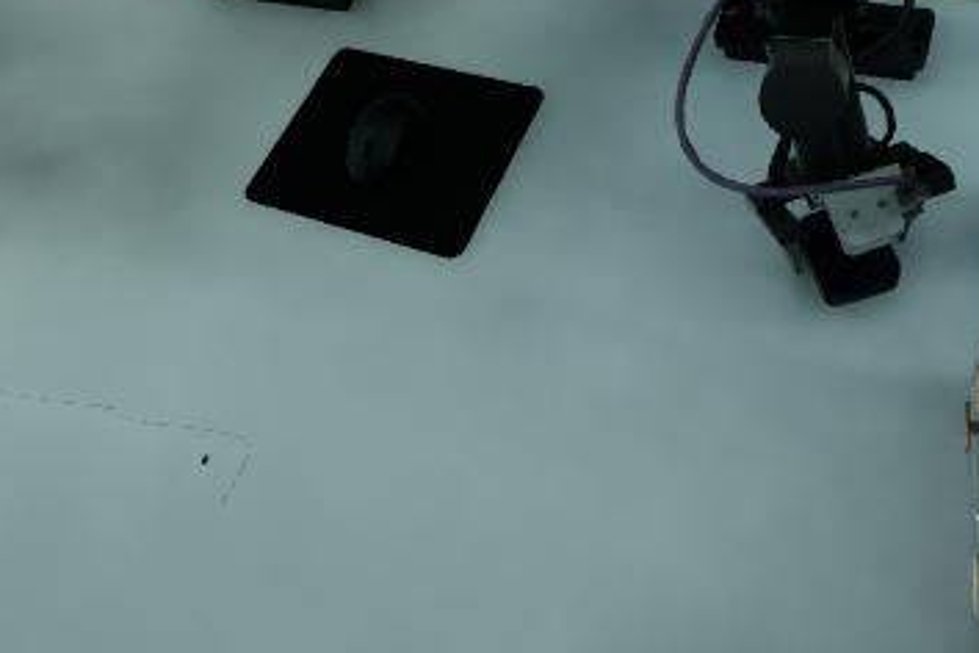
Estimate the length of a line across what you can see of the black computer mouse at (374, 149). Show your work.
Real span ≈ 9.8 cm
Edges: (356, 179), (408, 96)
Span in pixels = √((408 - 356)² + (179 - 96)²) = 98 px
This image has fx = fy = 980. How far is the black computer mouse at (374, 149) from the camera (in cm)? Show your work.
Depth = focal length × real span / span in pixels = 980 × 9.8 / 98 = 98.0 cm
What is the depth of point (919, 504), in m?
0.71
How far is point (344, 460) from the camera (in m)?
0.82
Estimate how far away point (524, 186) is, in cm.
93.5
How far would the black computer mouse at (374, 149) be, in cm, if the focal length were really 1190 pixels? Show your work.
Depth = focal length × real span / span in pixels = 1190 × 9.8 / 98 = 119.0 cm
